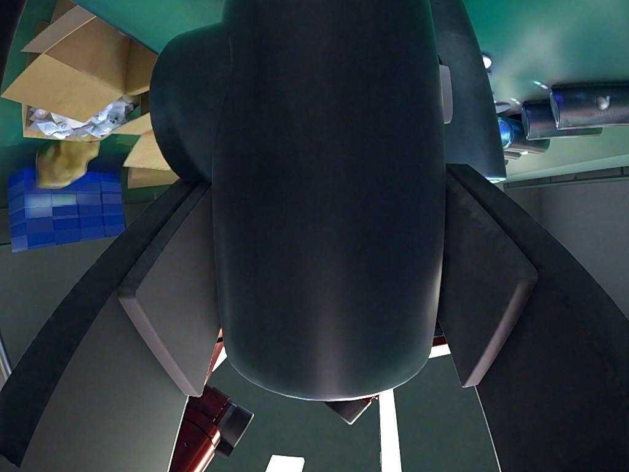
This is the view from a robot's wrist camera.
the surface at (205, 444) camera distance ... 37.3 centimetres
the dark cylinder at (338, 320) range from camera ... 4.0 centimetres
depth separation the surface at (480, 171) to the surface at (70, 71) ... 50.0 centimetres
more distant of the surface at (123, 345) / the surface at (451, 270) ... the surface at (451, 270)
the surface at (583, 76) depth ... 17.7 centimetres
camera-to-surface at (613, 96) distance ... 16.5 centimetres
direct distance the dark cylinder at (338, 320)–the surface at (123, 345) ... 3.0 centimetres
